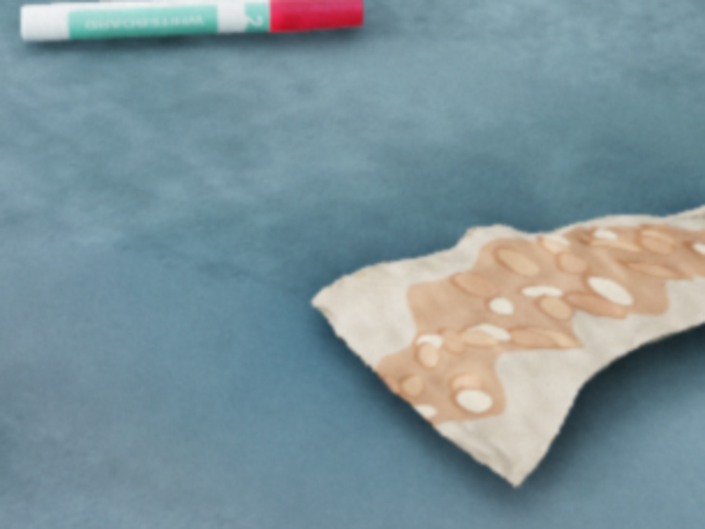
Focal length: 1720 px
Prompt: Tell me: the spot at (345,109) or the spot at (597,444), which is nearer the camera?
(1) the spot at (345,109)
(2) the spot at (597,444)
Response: (2)

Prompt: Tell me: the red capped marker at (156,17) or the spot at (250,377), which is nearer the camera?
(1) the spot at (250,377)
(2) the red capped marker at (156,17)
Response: (1)

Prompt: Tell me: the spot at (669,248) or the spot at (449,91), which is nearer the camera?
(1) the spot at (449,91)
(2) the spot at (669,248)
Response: (2)

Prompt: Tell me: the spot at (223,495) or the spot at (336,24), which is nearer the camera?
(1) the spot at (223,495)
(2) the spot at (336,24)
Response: (1)

